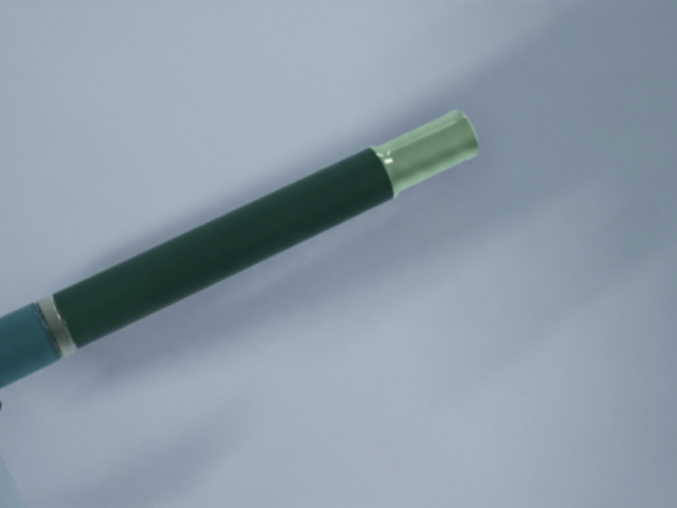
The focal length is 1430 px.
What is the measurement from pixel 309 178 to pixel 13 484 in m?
0.120

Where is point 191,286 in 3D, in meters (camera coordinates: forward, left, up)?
(0.259, 0.027, -0.006)

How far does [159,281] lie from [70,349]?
0.065 ft

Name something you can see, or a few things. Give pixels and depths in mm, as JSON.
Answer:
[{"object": "green pen barrel", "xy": [361, 191], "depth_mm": 265}]

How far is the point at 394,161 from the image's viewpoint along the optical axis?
0.267 m

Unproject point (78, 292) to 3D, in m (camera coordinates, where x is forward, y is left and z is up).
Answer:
(0.255, 0.046, -0.007)

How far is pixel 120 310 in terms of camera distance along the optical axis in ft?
0.838

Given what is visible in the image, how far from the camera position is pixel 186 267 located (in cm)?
25.8

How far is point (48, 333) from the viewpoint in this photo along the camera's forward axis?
25.2 cm

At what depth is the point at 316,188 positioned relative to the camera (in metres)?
0.264

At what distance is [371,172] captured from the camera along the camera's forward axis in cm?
26.5

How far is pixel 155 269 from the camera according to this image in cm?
25.7

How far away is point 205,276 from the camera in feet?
0.851
